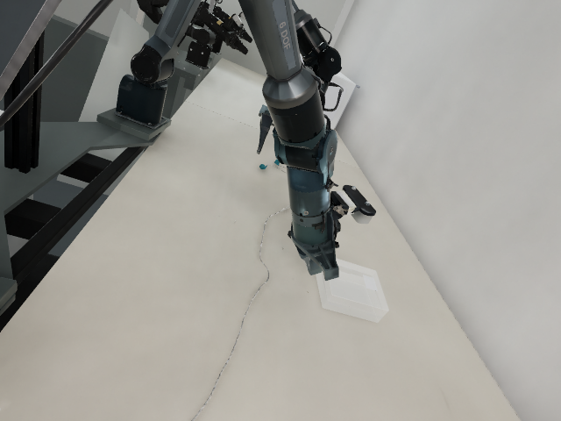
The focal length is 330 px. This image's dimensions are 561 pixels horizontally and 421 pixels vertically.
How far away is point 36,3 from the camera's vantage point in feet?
0.582

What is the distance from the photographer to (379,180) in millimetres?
1124

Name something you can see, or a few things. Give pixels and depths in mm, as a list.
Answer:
- clear case (355,281): 558 mm

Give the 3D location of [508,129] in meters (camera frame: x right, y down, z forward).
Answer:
(0.481, -0.171, 0.685)

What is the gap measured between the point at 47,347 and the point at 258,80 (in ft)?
6.444

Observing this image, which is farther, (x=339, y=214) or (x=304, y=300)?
(x=304, y=300)

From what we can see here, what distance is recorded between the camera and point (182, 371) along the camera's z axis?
353 millimetres

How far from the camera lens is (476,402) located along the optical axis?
491mm

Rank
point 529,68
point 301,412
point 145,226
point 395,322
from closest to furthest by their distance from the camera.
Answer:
point 301,412, point 145,226, point 395,322, point 529,68

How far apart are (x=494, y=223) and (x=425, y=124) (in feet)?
1.410

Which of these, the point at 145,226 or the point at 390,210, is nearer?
the point at 145,226

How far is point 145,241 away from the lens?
1.617 ft

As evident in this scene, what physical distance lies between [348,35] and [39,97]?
79.19 inches

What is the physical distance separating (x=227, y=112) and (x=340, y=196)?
854mm

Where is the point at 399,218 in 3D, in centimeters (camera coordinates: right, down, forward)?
(34.7, 2.4, 95.0)

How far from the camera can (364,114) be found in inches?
56.33

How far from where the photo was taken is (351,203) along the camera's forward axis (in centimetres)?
46.3

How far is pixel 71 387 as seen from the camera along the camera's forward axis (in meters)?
0.301
